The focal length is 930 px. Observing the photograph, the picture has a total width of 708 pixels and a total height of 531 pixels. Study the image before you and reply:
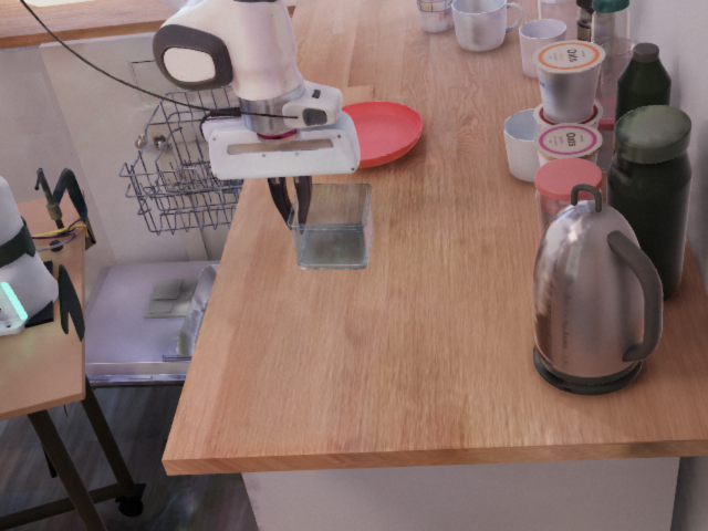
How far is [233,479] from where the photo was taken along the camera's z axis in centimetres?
222.6

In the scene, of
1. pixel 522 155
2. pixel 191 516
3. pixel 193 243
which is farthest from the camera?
pixel 193 243

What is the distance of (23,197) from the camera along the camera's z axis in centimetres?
247.9

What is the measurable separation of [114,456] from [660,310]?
1.409 metres

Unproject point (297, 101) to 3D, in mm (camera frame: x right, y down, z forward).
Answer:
(-71, -205, 1163)

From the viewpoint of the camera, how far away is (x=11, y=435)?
2449 mm

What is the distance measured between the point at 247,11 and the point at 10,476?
1.665 m

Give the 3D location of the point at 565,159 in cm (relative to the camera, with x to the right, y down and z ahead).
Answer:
(25.4, -12.7, 111.9)

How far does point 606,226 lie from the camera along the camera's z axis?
0.967 m

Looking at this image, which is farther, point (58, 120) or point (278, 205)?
point (58, 120)

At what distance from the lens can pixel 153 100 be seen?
226.3cm

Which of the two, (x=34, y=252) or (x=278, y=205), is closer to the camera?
(x=278, y=205)

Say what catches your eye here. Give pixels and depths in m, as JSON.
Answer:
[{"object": "silver kettle", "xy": [614, 285], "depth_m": 0.976}, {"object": "oatmeal tub", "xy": [559, 80], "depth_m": 1.200}, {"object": "clear plastic container", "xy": [345, 210], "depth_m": 1.347}]

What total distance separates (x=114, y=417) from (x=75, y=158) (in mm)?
680

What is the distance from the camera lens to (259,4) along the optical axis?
1.087m

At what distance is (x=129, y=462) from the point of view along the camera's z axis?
2314 mm

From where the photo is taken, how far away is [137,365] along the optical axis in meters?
2.188

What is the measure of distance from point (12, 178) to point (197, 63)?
1.491 m
